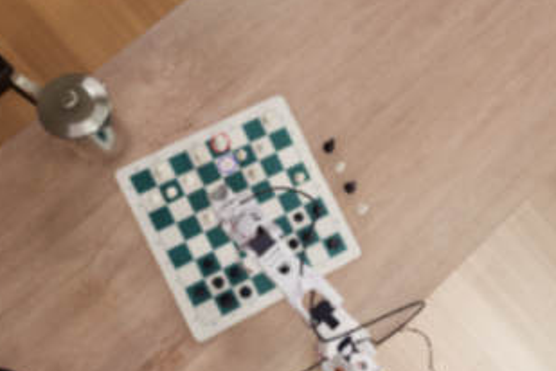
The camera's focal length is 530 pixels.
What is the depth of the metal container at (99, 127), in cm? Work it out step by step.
Real size ≈ 9.6 cm
Edge pixels: (69, 147), (121, 115)
Apparent size = sqrt((121 - 69)^2 + (147 - 115)^2) = 61 px
Distance from the camera = focal length * real size / apparent size = 530 * 9.6 / 61 = 83.4 cm
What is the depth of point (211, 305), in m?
0.97
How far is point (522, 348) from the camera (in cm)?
183.9
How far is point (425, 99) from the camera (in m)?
1.09
